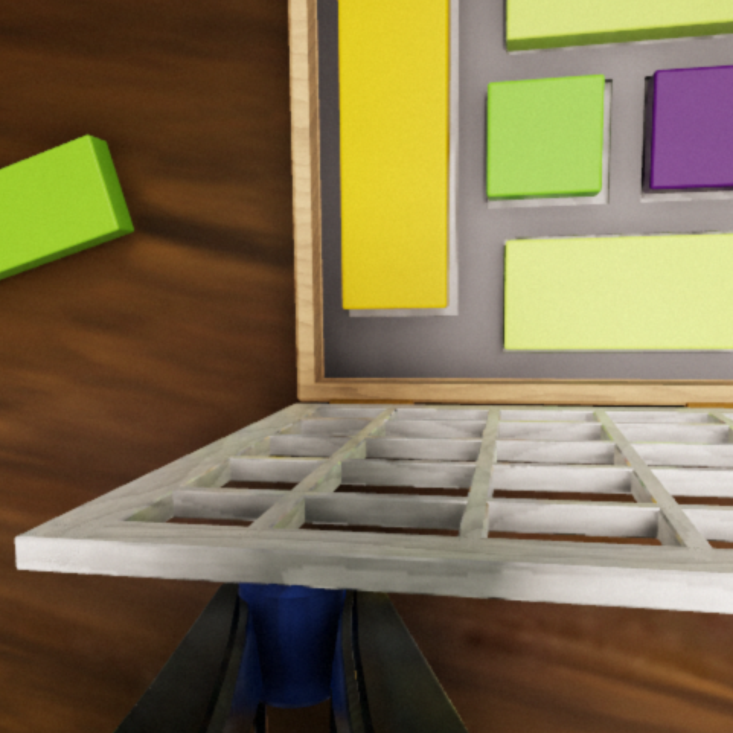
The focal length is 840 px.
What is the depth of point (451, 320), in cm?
22.0
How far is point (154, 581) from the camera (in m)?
0.258
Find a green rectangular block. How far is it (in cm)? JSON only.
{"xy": [38, 217], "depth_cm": 23.7}
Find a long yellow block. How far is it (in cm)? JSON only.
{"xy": [398, 174], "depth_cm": 21.1}
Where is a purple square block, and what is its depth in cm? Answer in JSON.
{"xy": [697, 139], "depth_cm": 19.4}
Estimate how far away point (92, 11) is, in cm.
23.7
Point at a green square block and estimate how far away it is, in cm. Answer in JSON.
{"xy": [567, 122], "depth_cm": 20.0}
